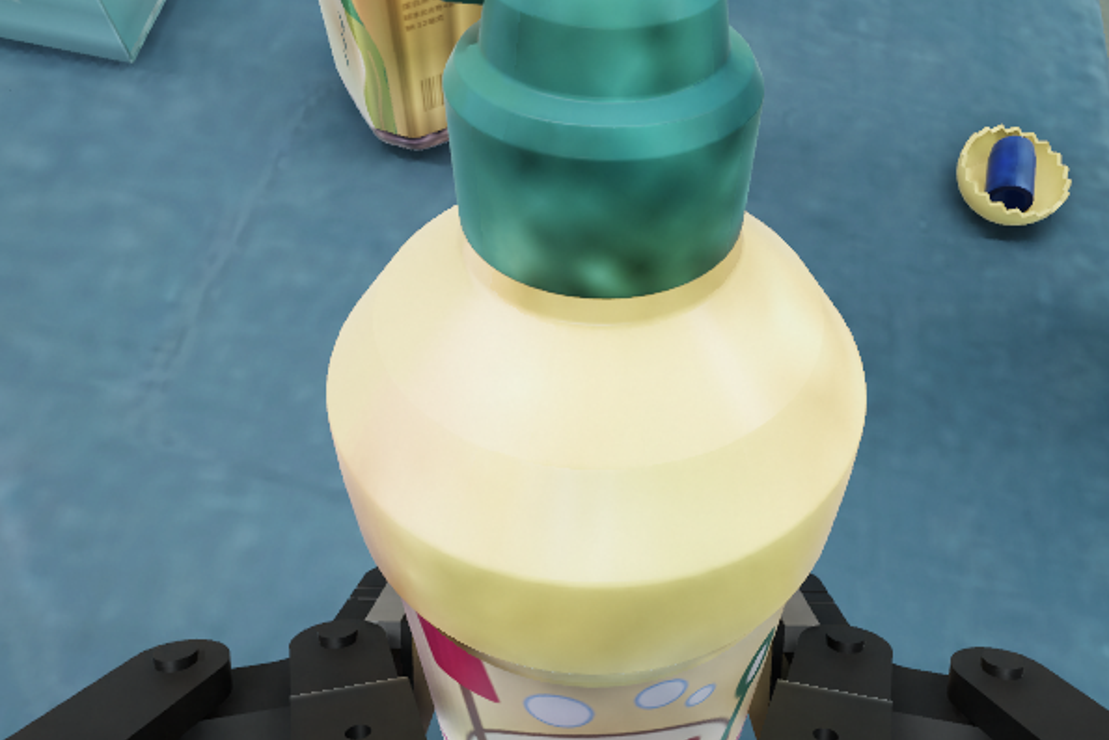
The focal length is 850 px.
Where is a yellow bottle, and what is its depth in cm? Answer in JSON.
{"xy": [616, 617], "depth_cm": 8.0}
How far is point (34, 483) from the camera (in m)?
0.276
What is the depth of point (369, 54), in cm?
29.8
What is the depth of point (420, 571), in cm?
8.4
